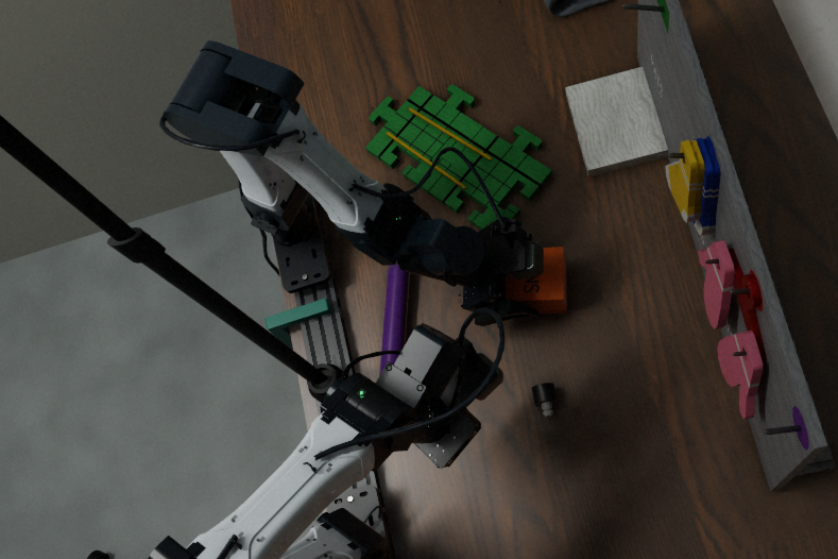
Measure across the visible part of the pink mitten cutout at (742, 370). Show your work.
True size ≈ 7.2 cm
Edges: (733, 334), (750, 396)
Apparent size = √((750 − 733)² + (396 − 334)²) = 64 px
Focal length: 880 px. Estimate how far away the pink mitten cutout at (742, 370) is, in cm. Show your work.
Depth = focal length × true size / apparent size = 880 × 7.2 / 64 = 99.0 cm
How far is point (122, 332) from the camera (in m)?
2.21
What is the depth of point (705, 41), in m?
1.31
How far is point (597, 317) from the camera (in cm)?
121.6
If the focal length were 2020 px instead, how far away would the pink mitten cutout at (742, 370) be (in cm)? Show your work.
Depth = focal length × true size / apparent size = 2020 × 7.2 / 64 = 227.2 cm
